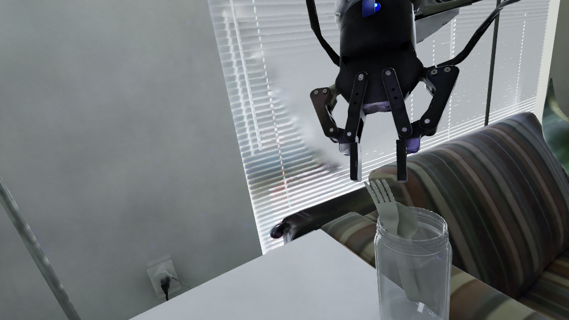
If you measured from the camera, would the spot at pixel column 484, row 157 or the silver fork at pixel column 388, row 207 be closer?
silver fork at pixel column 388, row 207
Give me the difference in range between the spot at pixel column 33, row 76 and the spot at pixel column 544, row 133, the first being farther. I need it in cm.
41
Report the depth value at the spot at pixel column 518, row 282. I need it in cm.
54
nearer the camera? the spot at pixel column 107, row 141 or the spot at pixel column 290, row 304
spot at pixel column 290, row 304
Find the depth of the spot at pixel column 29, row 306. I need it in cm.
63
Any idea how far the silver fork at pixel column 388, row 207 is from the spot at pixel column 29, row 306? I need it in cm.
91
